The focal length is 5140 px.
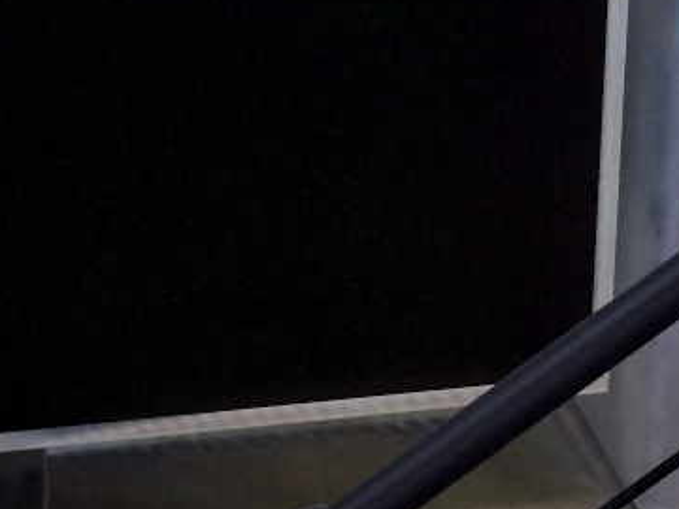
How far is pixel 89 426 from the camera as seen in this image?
10.079 feet

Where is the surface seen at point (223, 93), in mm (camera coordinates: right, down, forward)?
(-67, -93, 2977)

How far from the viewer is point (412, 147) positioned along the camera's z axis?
3022 mm

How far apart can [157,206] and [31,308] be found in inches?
3.82

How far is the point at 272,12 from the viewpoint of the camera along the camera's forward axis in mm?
2957

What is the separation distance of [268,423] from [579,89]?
0.280m

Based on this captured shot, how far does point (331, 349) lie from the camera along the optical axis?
308.1cm

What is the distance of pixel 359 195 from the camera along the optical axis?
9.943 ft

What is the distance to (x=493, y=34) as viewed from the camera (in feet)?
9.828

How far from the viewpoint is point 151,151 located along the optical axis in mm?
2986

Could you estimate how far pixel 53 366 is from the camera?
3045 millimetres

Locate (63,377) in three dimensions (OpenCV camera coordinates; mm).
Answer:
(-164, 73, 3051)

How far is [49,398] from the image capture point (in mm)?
3056

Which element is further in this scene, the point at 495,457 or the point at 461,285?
the point at 495,457

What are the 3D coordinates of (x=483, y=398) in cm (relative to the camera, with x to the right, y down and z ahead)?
(4.9, 4.9, 174.3)

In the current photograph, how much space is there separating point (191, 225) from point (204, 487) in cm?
32.8

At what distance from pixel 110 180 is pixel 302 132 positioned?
11.6 centimetres

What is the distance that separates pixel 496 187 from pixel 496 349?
0.371ft

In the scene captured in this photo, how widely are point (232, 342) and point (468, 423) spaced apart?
132.9 centimetres

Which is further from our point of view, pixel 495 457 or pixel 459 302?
pixel 495 457
